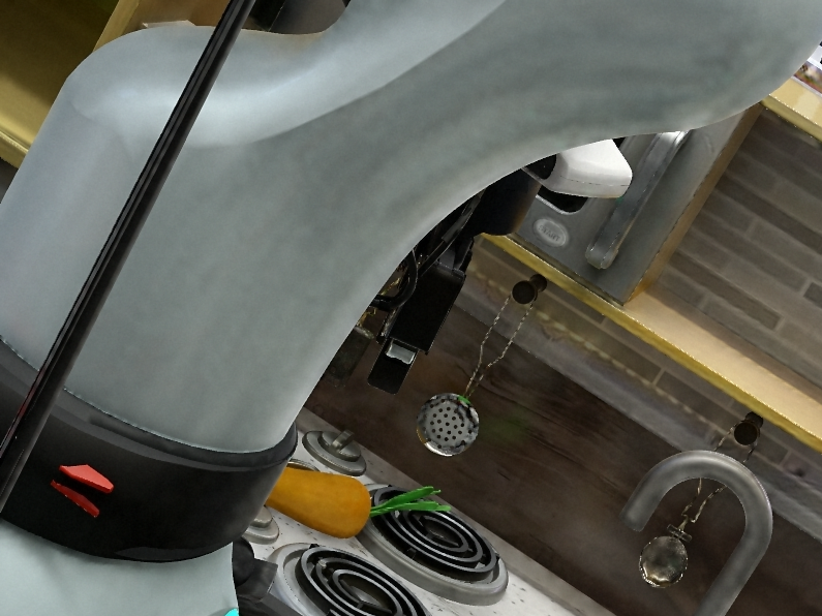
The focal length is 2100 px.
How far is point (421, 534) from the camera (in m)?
1.511
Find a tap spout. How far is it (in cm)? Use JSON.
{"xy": [665, 481], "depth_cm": 143.5}
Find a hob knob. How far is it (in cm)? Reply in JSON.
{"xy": [349, 453], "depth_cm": 158.8}
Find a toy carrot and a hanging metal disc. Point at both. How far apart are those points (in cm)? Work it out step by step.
Toy carrot: pixel (335, 518), depth ≈ 145.5 cm
Hanging metal disc: pixel (666, 566), depth ≈ 155.2 cm
Difference in the image plane ≈ 24.0 cm
Depth difference = 155.2 - 145.5 = 9.7 cm
Total distance = √(difference in the image plane² + depth difference²) = √(24.0² + 9.7²) = 25.9 cm
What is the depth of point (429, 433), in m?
1.561
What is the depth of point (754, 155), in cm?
151.1
